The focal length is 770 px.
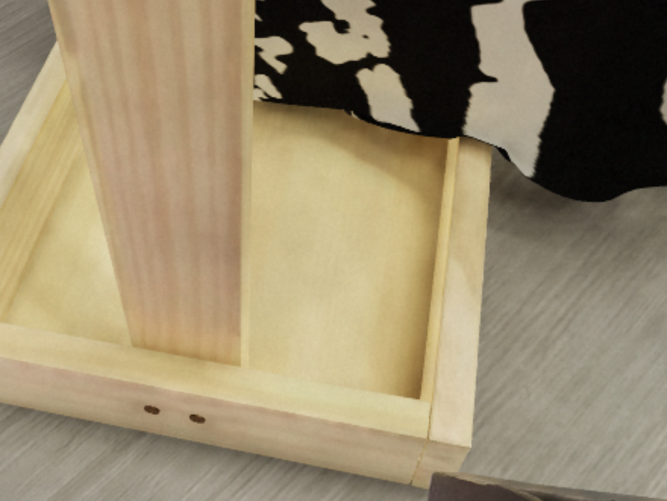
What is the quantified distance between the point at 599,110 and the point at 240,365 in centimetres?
18.1

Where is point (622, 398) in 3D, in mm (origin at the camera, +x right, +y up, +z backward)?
(131, -69, -372)

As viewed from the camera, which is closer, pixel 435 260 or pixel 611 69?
pixel 611 69

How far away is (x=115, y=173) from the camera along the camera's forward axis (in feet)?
0.738

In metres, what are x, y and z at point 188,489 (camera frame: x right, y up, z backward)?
(-0.064, -0.105, -0.330)

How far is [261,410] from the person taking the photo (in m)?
0.301

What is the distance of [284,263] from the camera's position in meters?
0.399

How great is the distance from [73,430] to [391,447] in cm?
14.7

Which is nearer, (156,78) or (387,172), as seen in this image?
(156,78)

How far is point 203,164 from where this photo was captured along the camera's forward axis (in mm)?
216

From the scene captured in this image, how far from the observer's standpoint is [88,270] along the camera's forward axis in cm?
38.9

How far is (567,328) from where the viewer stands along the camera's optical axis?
393mm

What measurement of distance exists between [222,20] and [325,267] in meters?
0.231

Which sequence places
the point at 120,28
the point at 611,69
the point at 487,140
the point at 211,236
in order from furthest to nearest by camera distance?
the point at 487,140
the point at 611,69
the point at 211,236
the point at 120,28

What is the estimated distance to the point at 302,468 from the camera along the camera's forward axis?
0.340 meters

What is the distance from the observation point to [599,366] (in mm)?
381

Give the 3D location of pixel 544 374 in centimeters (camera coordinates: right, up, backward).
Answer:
(9.8, -5.9, -37.7)

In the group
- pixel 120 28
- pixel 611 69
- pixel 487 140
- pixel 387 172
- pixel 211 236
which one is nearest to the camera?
pixel 120 28

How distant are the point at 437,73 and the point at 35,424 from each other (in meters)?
0.244

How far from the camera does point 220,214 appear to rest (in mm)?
233

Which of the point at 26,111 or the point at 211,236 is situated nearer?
the point at 211,236

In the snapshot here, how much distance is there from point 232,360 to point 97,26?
159mm

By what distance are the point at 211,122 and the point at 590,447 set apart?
9.60 inches
